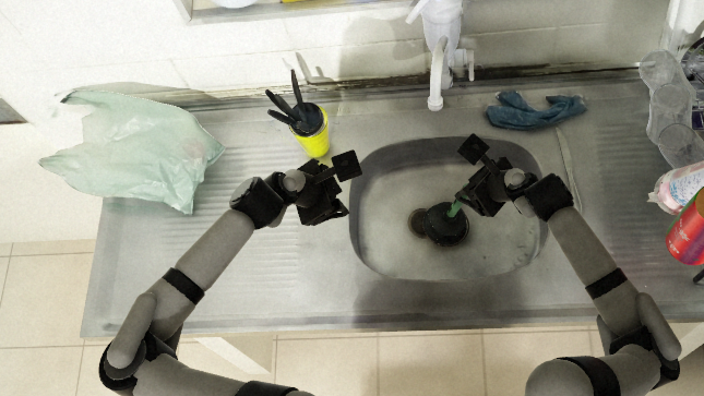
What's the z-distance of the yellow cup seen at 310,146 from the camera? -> 4.8 ft.
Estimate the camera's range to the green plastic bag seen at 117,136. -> 4.9 ft.
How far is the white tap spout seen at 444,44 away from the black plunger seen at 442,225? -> 1.5 ft.
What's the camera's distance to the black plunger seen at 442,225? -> 4.9 ft.
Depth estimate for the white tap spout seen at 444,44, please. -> 3.8 ft.
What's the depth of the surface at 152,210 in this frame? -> 5.1 ft.
